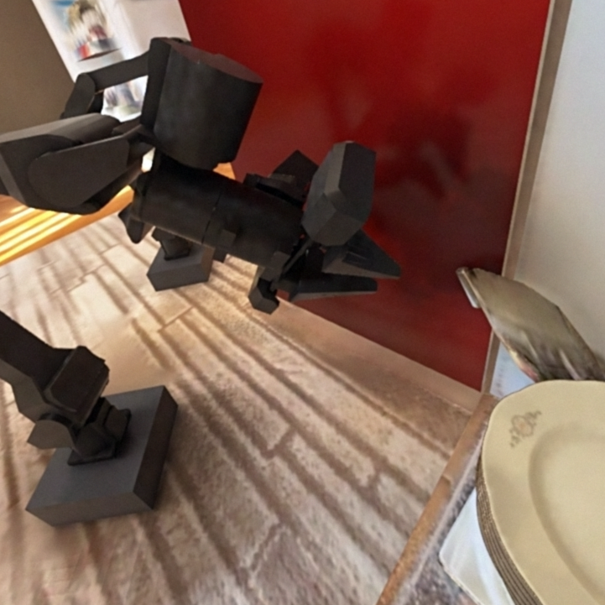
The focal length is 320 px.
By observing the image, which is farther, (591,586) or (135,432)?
(135,432)

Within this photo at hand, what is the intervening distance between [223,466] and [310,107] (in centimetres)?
48.6

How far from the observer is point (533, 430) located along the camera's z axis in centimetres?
28.5

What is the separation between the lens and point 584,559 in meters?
0.244

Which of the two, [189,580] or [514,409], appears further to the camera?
[189,580]

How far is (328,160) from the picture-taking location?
0.183 meters

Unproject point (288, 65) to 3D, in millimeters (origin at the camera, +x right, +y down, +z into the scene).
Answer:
(-14, -248, 276)

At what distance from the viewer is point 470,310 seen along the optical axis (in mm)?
362

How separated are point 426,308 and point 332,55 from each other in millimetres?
297

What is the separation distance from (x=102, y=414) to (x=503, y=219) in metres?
0.514

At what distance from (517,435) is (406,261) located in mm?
176

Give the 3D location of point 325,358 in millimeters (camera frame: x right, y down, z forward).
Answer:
(38, 76, 598)

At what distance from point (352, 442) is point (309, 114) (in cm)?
43.2

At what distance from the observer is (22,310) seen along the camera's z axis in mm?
873

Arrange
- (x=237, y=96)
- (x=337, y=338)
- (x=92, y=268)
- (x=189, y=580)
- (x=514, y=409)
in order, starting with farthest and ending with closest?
(x=92, y=268) → (x=337, y=338) → (x=189, y=580) → (x=514, y=409) → (x=237, y=96)

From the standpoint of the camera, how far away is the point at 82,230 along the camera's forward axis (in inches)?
46.86

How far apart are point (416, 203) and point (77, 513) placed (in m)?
0.562

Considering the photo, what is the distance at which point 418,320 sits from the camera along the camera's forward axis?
42.5cm

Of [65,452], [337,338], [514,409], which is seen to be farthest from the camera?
[337,338]

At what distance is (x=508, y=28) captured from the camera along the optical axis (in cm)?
17.4

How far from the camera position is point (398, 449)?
486 mm

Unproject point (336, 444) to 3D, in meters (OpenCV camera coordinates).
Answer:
(0.045, 0.174, 0.503)

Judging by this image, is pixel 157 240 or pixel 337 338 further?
pixel 157 240
